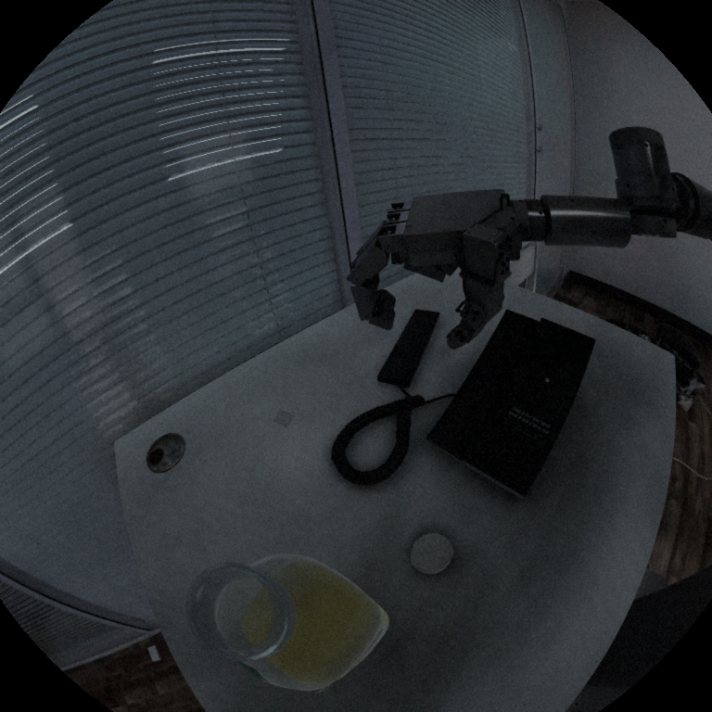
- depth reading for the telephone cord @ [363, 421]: 33.3cm
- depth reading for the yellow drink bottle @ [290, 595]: 6.5cm
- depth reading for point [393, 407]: 34.3cm
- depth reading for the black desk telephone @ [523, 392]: 26.8cm
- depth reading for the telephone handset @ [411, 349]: 43.2cm
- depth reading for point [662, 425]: 24.4cm
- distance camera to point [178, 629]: 15.7cm
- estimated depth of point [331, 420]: 35.7cm
